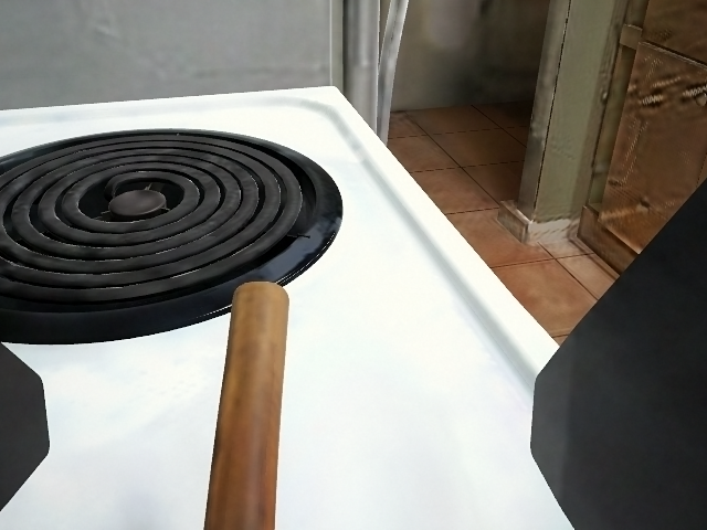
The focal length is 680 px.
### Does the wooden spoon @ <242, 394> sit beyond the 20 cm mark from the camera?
No.

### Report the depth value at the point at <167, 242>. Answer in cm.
Approx. 33.8 cm.

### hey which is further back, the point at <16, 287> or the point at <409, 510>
The point at <16, 287>.

